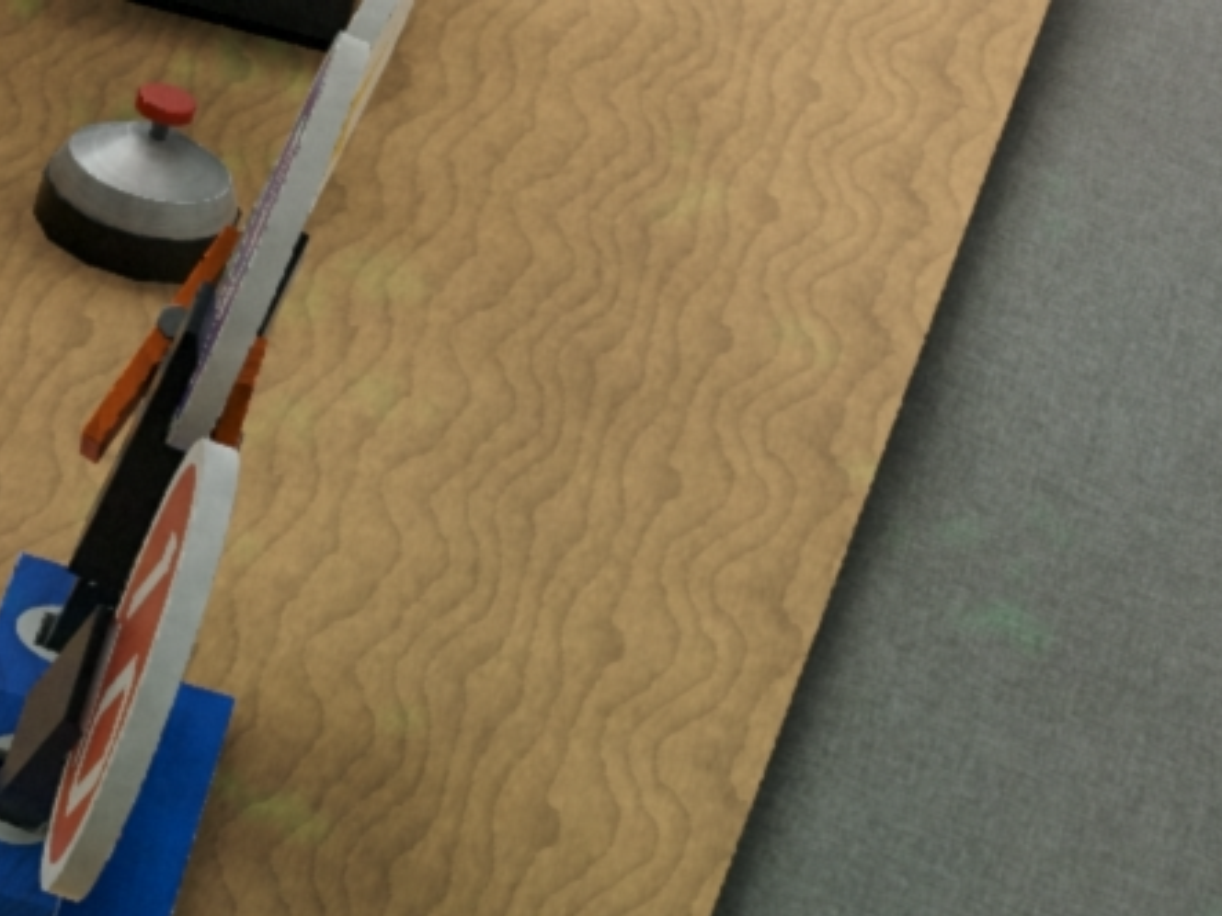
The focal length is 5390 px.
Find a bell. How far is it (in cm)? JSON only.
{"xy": [106, 194], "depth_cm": 96.3}
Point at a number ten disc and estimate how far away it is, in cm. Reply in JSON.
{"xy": [175, 542], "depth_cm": 68.5}
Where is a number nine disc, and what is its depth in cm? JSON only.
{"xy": [268, 233], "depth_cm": 72.3}
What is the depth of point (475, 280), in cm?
100.6
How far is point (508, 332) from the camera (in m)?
0.992
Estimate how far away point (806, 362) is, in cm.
101.5
